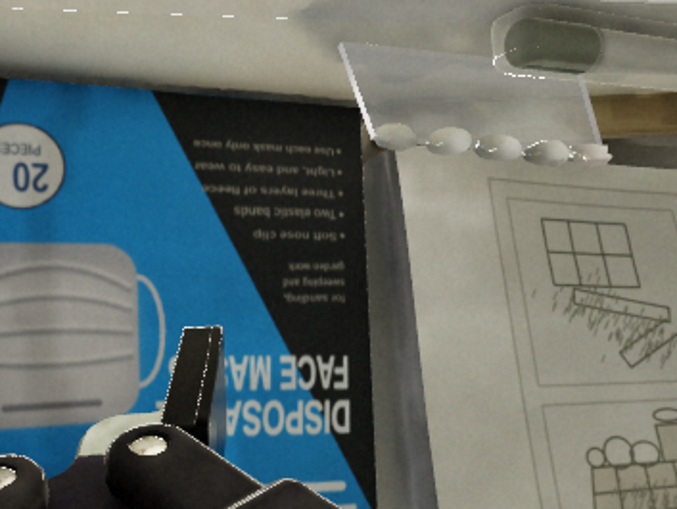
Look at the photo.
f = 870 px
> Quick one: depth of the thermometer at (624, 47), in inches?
Approx. 8in.
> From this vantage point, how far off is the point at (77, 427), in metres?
Approx. 0.23m.
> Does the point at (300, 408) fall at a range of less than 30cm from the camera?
Yes.
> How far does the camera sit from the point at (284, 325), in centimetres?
Approx. 26cm.
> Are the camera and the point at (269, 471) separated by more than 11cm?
Yes.
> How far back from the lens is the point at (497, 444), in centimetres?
Approx. 26cm.
